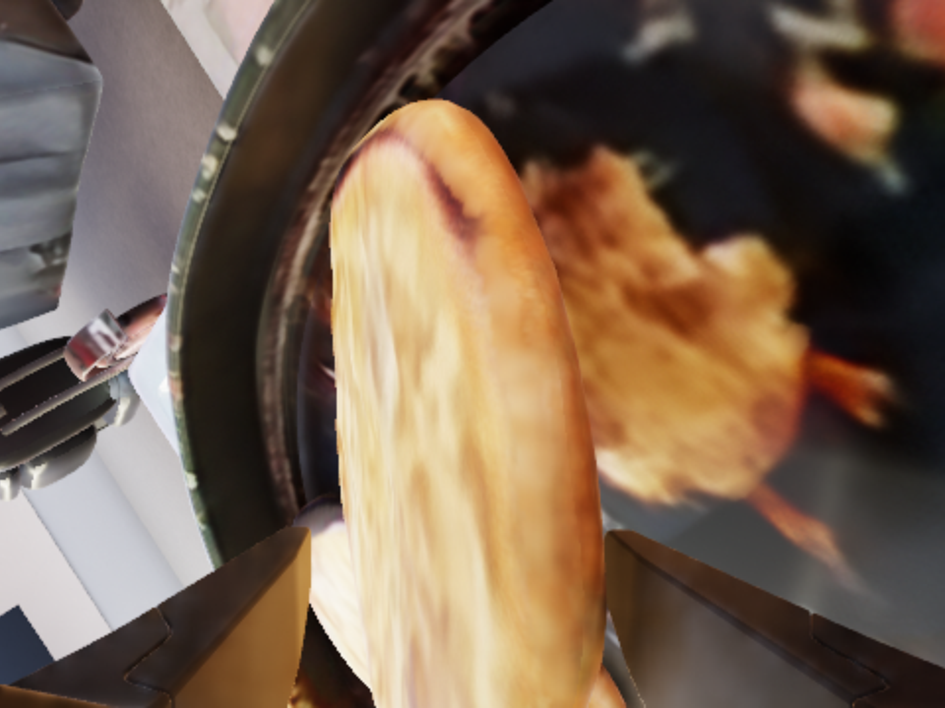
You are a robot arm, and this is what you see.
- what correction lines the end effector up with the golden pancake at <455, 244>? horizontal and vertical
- Roughly 0.0 centimeters to the left and 5.2 centimeters up.
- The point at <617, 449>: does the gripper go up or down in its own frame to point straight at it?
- In the tool frame, pointing straight at the point at <617, 449> requires the gripper to move down.
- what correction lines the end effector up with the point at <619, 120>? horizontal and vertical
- Roughly 4.5 centimeters to the right and 8.0 centimeters up.
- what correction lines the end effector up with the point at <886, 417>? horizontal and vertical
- Roughly 10.4 centimeters to the right and 1.1 centimeters up.
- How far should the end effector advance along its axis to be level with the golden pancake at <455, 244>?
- Roughly 0.7 centimeters ahead of the tips.
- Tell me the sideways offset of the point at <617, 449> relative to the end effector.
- Looks like 5.9 centimeters to the right.
